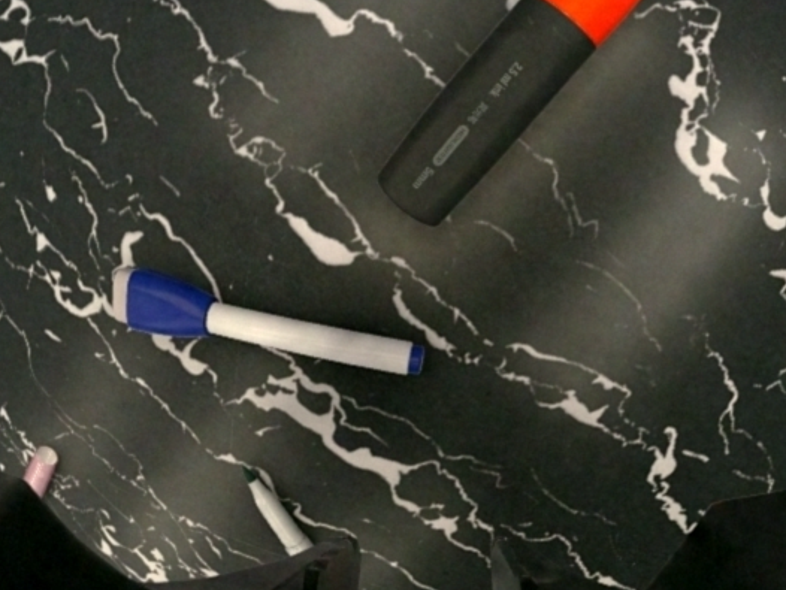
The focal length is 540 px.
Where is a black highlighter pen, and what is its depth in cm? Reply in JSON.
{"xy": [472, 114], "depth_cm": 15.1}
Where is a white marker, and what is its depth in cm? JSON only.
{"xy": [372, 357], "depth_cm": 16.3}
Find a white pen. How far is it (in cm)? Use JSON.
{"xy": [266, 502], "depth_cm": 17.4}
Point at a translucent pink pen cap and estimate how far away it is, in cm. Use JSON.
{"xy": [39, 469], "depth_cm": 17.6}
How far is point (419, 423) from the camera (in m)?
0.175
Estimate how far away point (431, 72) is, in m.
0.164
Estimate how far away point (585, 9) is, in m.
0.144
